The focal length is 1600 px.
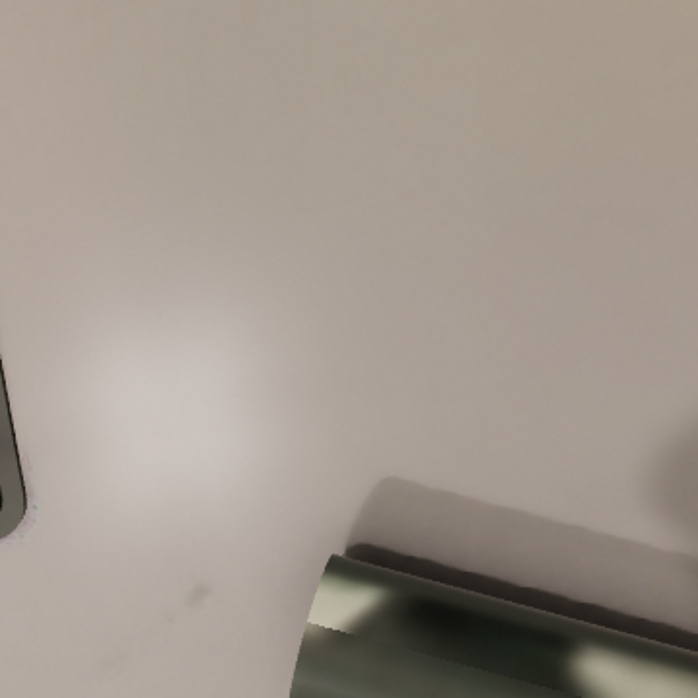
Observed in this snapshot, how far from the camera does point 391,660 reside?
290 millimetres

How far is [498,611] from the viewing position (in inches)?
11.69

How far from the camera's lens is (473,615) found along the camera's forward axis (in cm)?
29.5

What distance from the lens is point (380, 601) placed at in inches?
11.60

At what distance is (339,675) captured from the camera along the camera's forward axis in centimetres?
29.1

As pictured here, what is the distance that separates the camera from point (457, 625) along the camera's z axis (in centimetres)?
29.3

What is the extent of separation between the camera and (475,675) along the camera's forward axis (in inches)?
11.35
